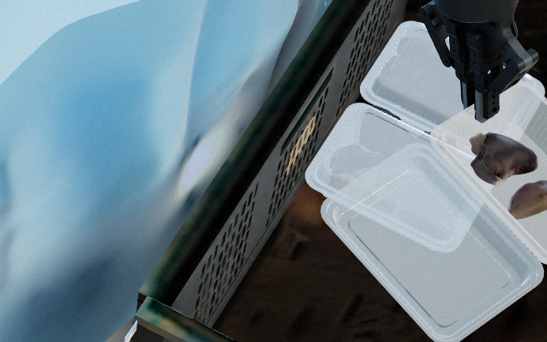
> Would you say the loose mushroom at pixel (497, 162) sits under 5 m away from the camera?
yep
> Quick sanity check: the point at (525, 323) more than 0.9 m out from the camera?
yep
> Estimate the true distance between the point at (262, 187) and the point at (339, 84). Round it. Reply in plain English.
0.2 m
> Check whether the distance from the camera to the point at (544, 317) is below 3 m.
yep
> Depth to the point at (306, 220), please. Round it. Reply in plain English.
2.2 m, roughly.
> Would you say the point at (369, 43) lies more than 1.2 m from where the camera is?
yep
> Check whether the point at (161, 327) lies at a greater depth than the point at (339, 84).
nope
